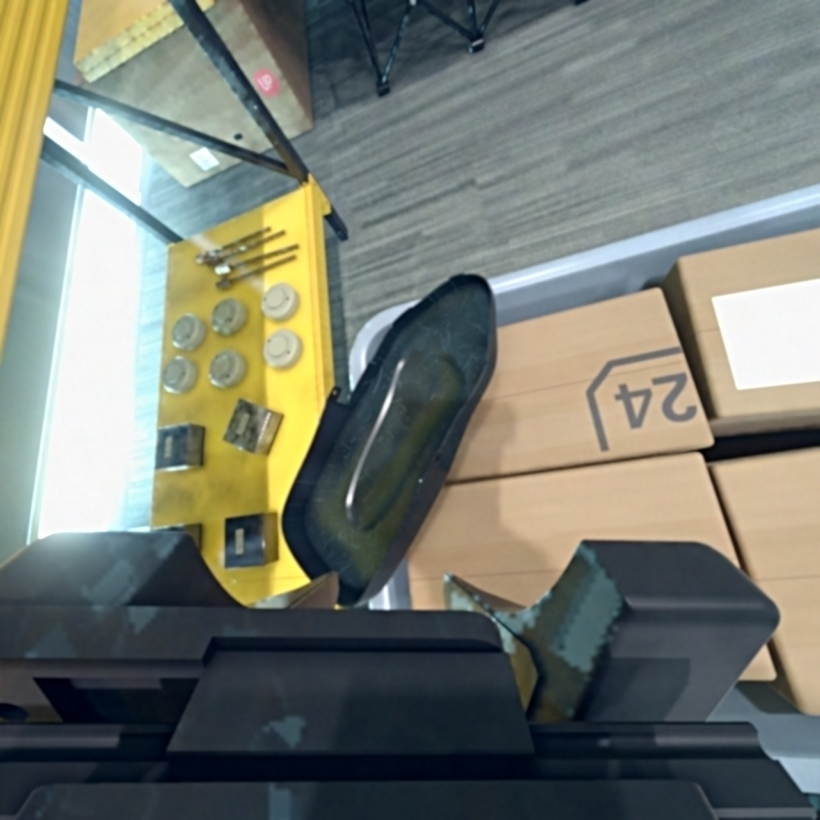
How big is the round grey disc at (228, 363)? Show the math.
Actual span ≈ 9.1 cm
Opposite edges: (221, 386), (233, 350)
Span in the image = sqrt((233 - 221)^2 + (386 - 350)^2) = 38 px
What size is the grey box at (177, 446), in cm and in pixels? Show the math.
Actual span ≈ 10.9 cm
Opposite edges: (156, 445), (204, 448)
Span in the image = sqrt((204 - 156)^2 + (448 - 445)^2) = 48 px
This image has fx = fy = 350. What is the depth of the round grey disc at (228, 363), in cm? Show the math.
Depth = focal length * actual span / span in the image = 350 * 9.1 / 38 = 83.8 cm
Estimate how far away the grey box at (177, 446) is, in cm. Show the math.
Depth = focal length * actual span / span in the image = 350 * 10.9 / 48 = 79.5 cm
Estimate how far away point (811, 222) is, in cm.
31.1
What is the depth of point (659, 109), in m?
0.886
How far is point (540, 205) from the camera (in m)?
0.932
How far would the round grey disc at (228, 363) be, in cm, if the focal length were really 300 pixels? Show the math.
Depth = focal length * actual span / span in the image = 300 * 9.1 / 38 = 71.8 cm
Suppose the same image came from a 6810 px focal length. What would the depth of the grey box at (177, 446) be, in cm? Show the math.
Depth = focal length * actual span / span in the image = 6810 * 10.9 / 48 = 1546.4 cm
